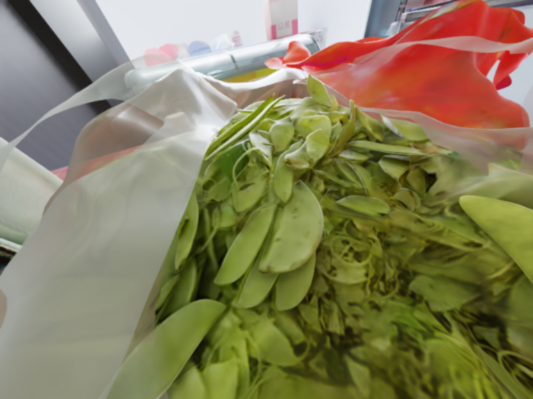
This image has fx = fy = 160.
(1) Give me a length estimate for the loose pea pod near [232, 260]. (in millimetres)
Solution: 62 millimeters.
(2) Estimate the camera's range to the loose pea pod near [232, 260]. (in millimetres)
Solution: 100 millimeters.
